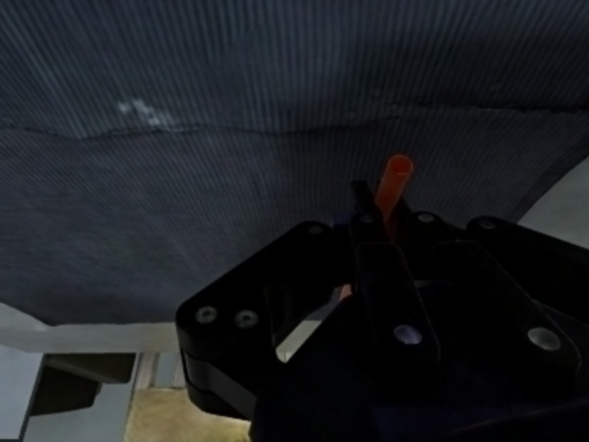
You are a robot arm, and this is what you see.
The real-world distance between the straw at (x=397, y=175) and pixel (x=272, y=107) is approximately 2 in.
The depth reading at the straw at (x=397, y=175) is 5 in.
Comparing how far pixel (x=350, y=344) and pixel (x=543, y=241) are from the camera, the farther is pixel (x=543, y=241).
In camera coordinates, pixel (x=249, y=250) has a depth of 11 in.
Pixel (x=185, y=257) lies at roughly 11 in from the camera.
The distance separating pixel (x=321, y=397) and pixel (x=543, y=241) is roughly 3 in.
